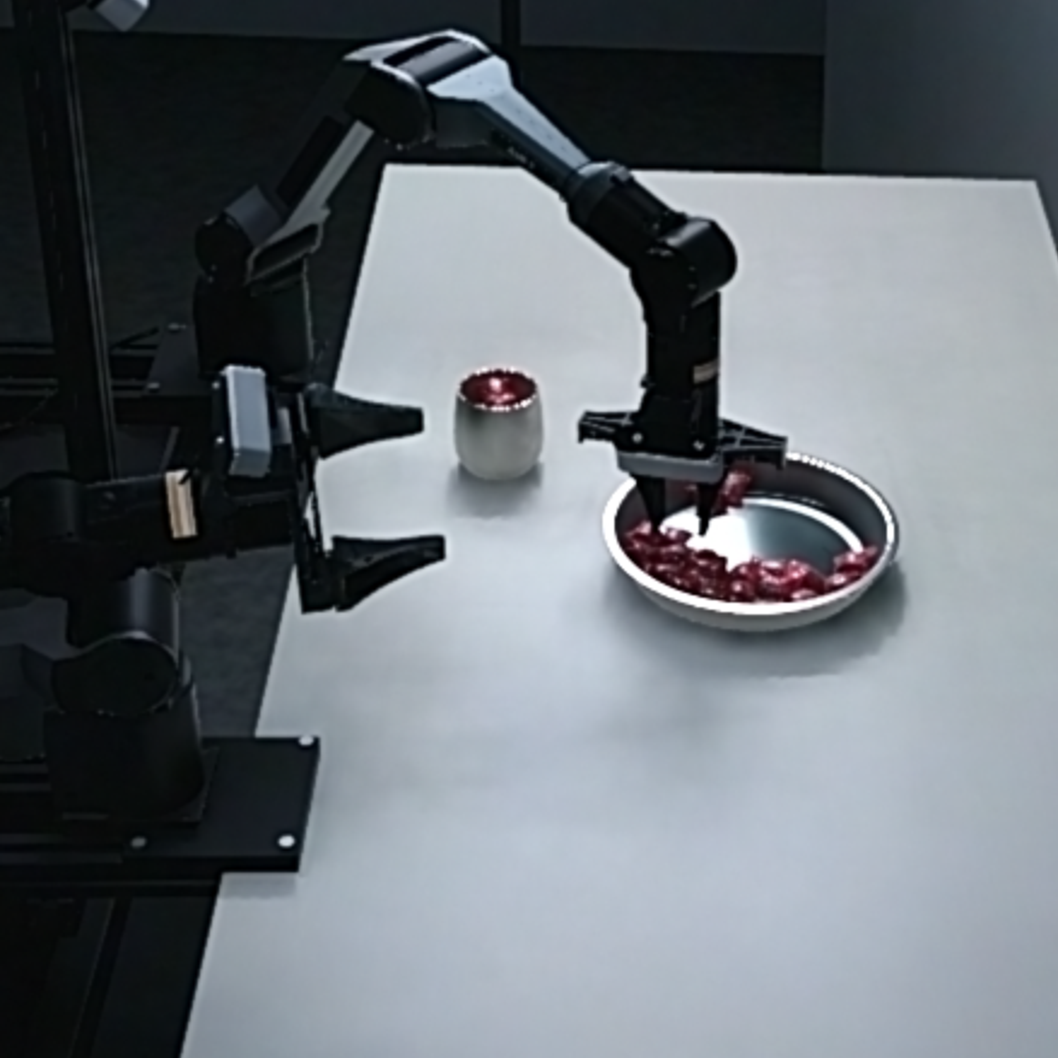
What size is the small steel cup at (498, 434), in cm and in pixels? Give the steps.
Actual size ~ 9.5 cm
Opposite edges: (498, 368), (498, 478)
Size in pixels = 478 - 368 = 110 px
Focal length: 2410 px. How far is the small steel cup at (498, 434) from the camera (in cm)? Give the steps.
Distance from the camera = focal length * actual size / size in pixels = 2410 * 9.5 / 110 = 208.1 cm
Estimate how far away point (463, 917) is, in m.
1.549
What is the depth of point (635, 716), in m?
1.738
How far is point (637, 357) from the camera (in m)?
2.186
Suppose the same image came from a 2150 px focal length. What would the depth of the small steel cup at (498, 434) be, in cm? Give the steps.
Distance from the camera = focal length * actual size / size in pixels = 2150 * 9.5 / 110 = 185.7 cm
